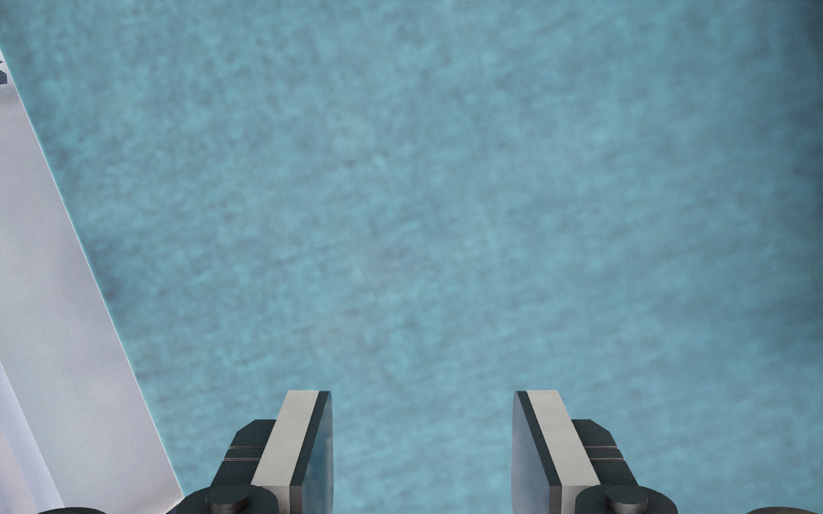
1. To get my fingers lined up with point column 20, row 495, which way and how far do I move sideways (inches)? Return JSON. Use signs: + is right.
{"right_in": -7.9}
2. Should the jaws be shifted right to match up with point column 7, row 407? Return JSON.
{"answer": false}
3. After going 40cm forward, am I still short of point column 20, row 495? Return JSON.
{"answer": false}
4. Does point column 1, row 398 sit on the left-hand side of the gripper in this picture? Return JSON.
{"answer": true}
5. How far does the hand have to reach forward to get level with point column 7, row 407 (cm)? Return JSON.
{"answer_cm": 31.6}
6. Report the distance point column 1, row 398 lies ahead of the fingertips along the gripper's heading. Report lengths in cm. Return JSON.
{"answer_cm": 31.5}
